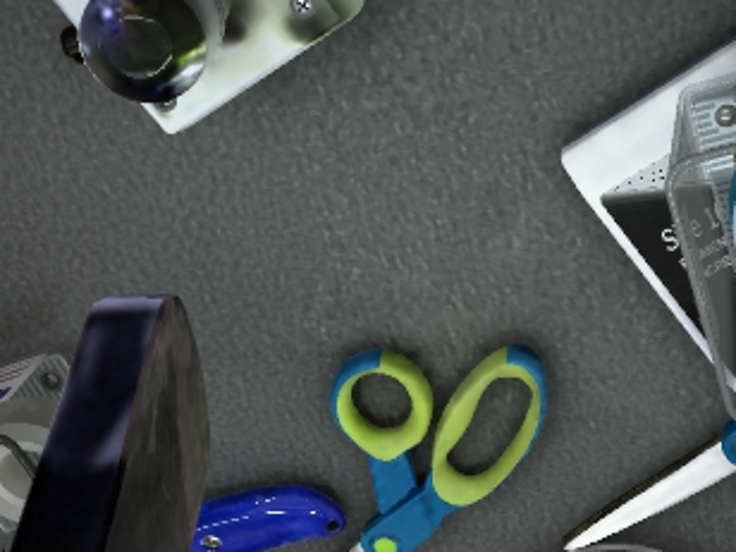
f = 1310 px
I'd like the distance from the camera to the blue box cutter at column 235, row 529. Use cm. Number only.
57.1
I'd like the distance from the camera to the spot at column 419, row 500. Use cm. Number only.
55.4
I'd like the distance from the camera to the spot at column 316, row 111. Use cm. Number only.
48.1
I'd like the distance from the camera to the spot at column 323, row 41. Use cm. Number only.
46.6
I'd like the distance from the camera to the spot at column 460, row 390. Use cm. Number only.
52.5
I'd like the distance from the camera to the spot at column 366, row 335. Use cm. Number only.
52.7
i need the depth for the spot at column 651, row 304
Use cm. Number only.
50.5
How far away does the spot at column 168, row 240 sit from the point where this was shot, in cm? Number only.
51.6
